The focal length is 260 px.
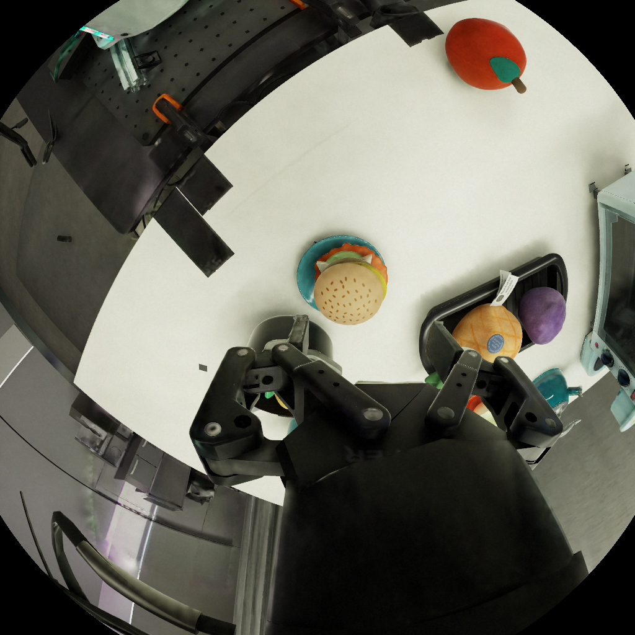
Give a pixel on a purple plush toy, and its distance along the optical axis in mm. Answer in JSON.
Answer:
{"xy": [539, 308], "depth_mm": 238}

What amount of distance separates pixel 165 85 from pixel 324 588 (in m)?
0.402

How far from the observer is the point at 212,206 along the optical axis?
24.7cm

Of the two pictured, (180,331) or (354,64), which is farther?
(180,331)

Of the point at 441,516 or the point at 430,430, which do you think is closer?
the point at 441,516

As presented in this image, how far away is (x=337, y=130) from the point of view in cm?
20.2

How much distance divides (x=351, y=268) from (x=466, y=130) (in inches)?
7.88

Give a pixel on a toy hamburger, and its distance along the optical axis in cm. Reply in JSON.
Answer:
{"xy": [355, 289], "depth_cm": 22.4}

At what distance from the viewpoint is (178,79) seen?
17.8cm

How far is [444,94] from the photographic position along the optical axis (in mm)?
168

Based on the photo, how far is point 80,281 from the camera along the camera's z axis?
3.769ft

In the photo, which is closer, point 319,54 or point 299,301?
point 299,301

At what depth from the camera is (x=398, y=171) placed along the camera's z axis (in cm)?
22.2

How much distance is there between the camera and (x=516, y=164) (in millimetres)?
196

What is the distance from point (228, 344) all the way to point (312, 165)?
26.0 cm

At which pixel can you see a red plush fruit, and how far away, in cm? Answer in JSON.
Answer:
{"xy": [466, 68], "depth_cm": 12.4}

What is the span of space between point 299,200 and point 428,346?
7.35 inches

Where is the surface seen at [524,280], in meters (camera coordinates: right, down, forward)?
(0.287, -0.051, 0.275)

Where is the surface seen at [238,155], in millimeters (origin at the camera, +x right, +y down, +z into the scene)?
(-80, -164, 216)

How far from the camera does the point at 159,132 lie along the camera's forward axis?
8.57 inches
